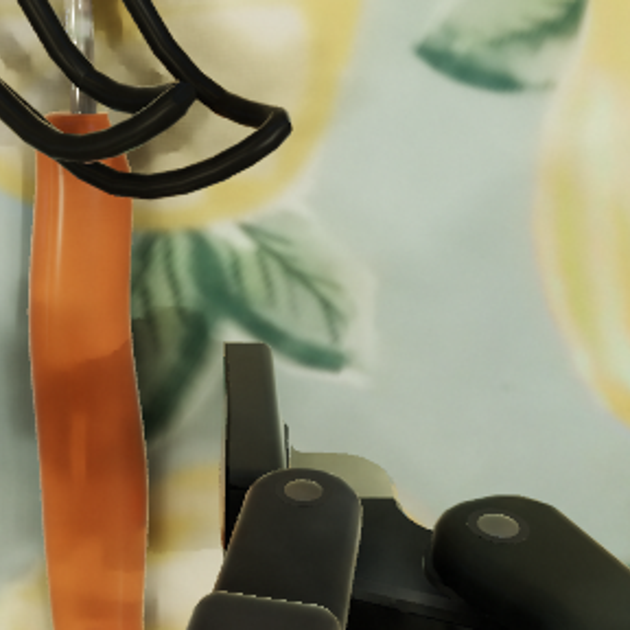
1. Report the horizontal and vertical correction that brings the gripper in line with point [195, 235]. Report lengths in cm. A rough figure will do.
1 cm right, 2 cm up.
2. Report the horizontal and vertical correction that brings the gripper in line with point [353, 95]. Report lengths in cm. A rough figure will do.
4 cm right, 4 cm up.
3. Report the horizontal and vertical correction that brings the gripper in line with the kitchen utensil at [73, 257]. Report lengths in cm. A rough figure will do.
0 cm left, 2 cm up.
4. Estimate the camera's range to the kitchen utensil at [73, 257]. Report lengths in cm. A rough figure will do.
15 cm.
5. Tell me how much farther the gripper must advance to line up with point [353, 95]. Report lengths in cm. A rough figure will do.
2 cm.
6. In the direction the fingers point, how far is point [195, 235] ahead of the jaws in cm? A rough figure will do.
2 cm.
